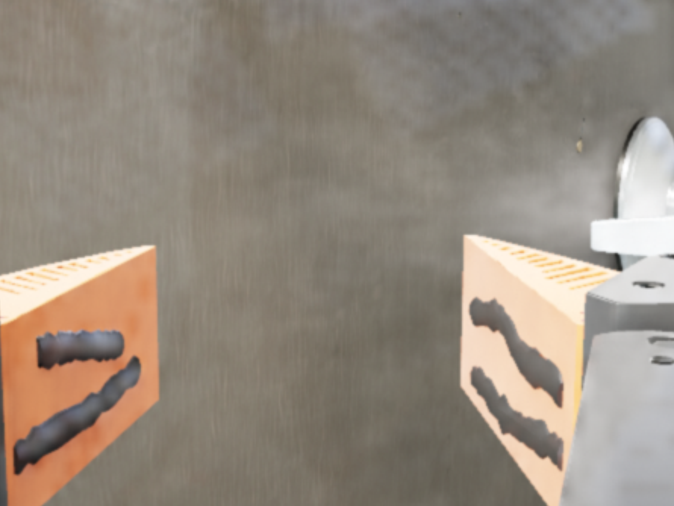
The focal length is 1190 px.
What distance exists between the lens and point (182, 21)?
0.957 ft

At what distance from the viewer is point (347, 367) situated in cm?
36.9

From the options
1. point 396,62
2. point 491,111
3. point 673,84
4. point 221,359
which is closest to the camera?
point 221,359

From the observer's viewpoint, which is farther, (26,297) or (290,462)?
(290,462)

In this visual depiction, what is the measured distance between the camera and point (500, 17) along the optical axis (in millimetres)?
449

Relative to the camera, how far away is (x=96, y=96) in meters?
0.27

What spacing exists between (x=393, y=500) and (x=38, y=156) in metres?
0.20

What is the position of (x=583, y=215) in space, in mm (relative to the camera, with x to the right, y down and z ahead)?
(110, -17, 537)

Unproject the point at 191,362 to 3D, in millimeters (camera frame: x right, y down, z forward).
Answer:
(-37, 28, 303)

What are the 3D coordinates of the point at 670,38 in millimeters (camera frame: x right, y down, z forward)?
(174, -112, 629)

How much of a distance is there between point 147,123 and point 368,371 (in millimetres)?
132

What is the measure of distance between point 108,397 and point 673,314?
8.2 centimetres

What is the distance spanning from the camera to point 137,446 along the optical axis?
11.30 inches

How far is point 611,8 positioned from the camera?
55.0 cm

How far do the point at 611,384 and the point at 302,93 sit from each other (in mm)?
241

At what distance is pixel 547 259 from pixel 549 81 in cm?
32.6

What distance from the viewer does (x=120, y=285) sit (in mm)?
177

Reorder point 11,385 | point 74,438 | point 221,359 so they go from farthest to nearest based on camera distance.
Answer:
point 221,359 → point 74,438 → point 11,385

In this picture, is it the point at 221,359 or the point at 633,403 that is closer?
the point at 633,403

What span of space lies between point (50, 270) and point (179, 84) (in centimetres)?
12.8

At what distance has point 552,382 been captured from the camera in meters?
0.15

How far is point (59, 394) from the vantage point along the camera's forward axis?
0.16 m

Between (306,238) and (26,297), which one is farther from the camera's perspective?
(306,238)
